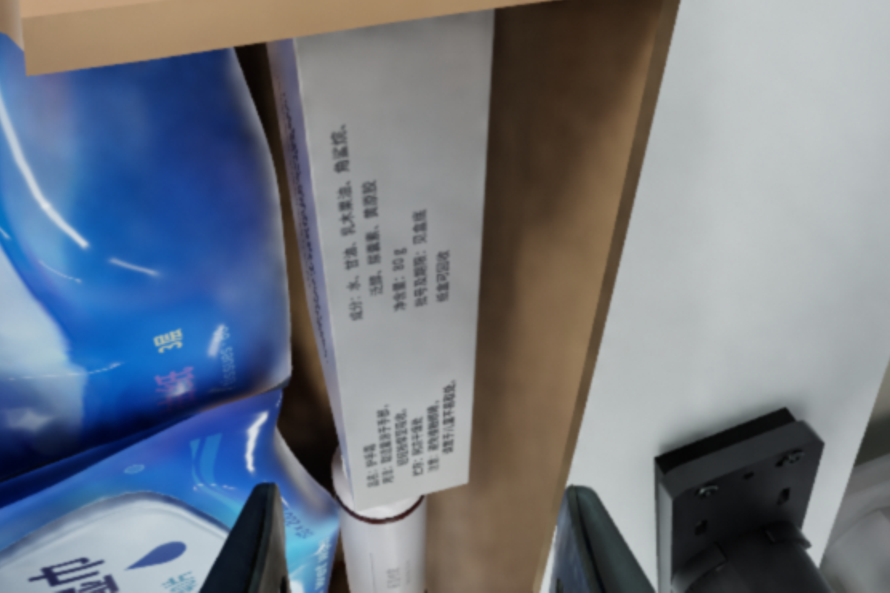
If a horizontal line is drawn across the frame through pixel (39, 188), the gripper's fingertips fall below it.
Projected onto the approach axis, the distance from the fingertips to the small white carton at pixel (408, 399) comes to 3.1 cm.
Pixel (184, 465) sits 8.5 cm from the gripper's fingertips.
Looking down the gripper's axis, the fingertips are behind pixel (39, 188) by 2.2 cm.
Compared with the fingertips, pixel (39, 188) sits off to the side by 5.2 cm to the left.
